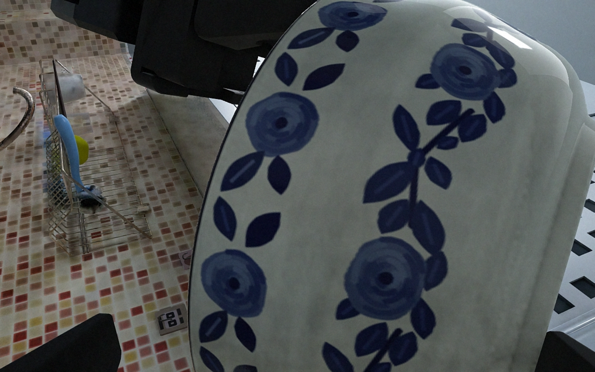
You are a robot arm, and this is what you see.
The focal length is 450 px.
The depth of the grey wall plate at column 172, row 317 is 84.1 cm.
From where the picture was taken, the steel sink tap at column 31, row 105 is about 118.0 cm away.
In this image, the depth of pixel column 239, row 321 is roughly 9.5 cm.
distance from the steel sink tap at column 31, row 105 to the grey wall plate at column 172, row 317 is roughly 73.4 cm
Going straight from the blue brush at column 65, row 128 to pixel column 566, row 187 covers 106.3 cm.
